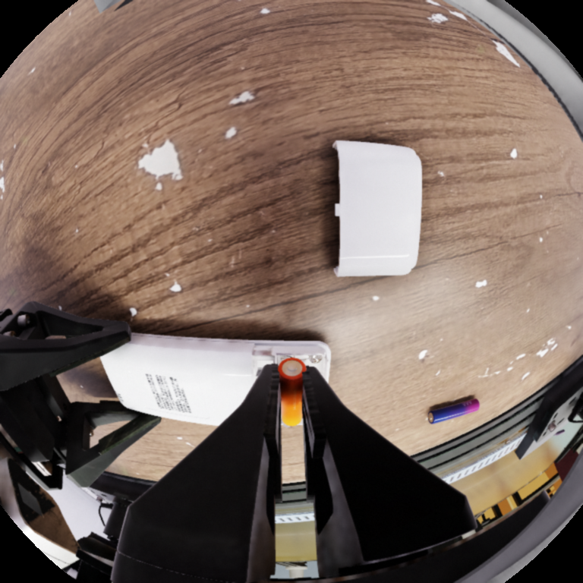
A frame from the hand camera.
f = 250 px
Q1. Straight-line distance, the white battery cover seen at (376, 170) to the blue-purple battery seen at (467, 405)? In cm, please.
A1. 17.0cm

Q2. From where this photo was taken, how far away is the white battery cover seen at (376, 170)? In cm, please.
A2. 7.9cm

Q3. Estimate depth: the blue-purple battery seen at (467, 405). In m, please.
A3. 0.136m

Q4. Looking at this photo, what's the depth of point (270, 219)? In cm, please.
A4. 9.9cm

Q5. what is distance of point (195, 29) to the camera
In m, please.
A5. 0.063m

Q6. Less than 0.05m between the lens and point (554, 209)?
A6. nope

